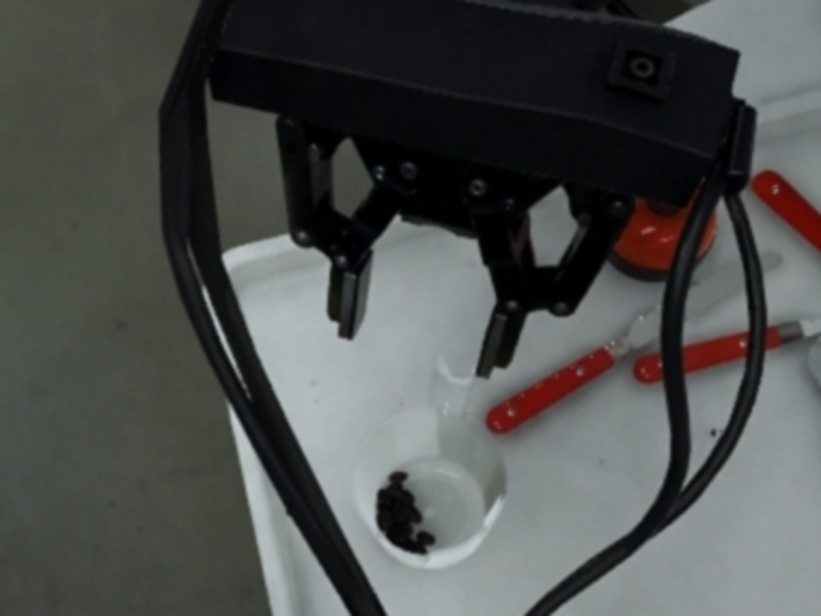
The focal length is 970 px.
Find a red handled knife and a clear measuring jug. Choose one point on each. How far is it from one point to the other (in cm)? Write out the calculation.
Red handled knife: pixel (503, 414), depth ≈ 58.5 cm
Clear measuring jug: pixel (460, 509), depth ≈ 57.8 cm
Offset in the image plane ≈ 6.3 cm
Depth offset = 58.5 − 57.8 = 0.7 cm
Distance = √(offset in the image plane² + depth offset²) = √(6.3² + 0.7²) = 6.3 cm
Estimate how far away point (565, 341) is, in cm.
60.5
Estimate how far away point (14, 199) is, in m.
1.581
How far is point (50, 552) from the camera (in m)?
1.381
